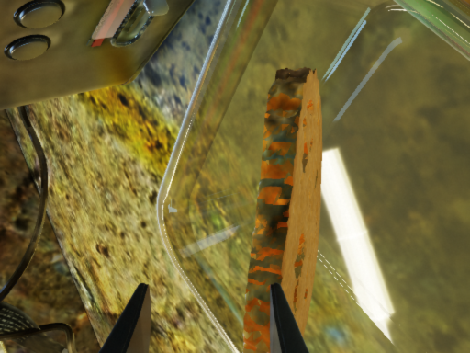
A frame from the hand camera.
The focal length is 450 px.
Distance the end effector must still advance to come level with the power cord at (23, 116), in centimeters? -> 36.6 cm.
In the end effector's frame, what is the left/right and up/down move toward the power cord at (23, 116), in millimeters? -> Left: 224 mm and down: 54 mm.
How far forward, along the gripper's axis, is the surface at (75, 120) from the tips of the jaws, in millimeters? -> 279 mm.
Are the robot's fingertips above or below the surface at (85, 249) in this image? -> Below.
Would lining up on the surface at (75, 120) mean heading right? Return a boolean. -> False
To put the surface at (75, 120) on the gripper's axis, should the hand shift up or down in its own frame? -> Down.
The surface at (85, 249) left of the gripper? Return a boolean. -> True
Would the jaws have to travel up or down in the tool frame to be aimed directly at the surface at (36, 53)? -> Up.
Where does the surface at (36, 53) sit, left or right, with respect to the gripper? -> Left.
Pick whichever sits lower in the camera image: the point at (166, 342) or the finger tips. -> The point at (166, 342).
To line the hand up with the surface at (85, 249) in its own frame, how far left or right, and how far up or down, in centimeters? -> Left: 15.7 cm and down: 18.9 cm.
